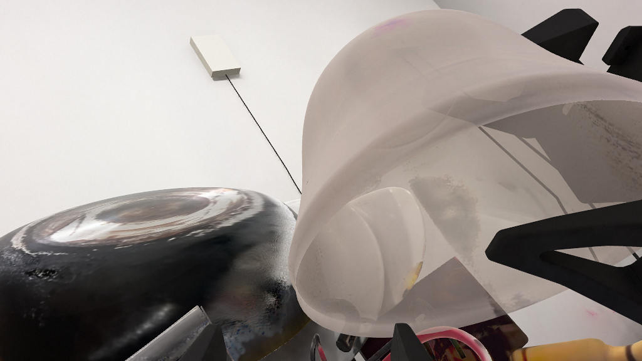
Does the ray from the fingers go within 5cm of the spot at x=230, y=306?
Answer: no
Which way to the spot at x=484, y=350 from the tool tip, left or right?
Answer: right
Is the spot at x=623, y=62 less than 49cm from the gripper's fingertips?
Answer: yes
I want to know how far the spot at x=484, y=350 is from the camera. (in centimeters)
Answer: about 21.4cm
